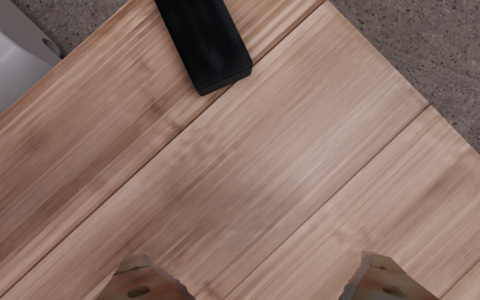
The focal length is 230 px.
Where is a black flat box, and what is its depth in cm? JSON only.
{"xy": [198, 21], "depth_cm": 22.2}
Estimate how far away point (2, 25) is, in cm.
46.6
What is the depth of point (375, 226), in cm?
24.3
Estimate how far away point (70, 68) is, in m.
0.248
